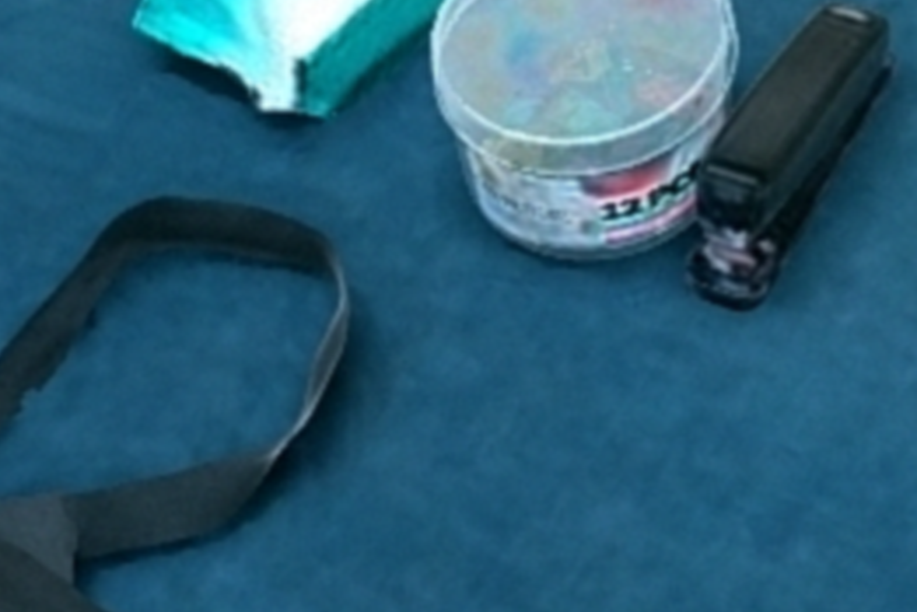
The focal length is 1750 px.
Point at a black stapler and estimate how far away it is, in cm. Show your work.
Pixel: (750, 246)
Edge pixels: (693, 297), (863, 7)
Size in pixels = sqrt((863 - 693)**2 + (297 - 7)**2) = 336 px
Real size ~ 12.7 cm
Depth = focal length * real size / size in pixels = 1750 * 12.7 / 336 = 66.1 cm
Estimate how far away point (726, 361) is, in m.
0.618
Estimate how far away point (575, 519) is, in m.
0.595
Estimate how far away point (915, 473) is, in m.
0.585
